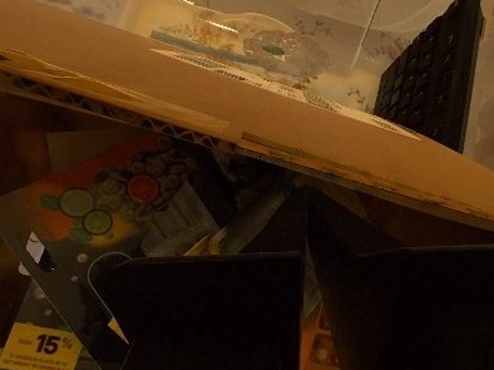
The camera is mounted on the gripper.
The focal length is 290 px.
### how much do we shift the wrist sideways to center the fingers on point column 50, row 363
Left: 17.1 centimeters.

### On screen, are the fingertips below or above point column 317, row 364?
Above.

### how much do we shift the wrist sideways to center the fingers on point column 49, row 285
Left: 15.2 centimeters.

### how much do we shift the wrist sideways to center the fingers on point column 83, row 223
Left: 13.8 centimeters.

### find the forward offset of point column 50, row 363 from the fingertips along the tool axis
Approx. 1.9 centimeters.

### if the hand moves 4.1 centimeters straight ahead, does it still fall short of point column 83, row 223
Yes.

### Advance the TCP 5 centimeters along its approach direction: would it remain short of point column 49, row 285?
No.

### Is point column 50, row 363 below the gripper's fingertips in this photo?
Yes.

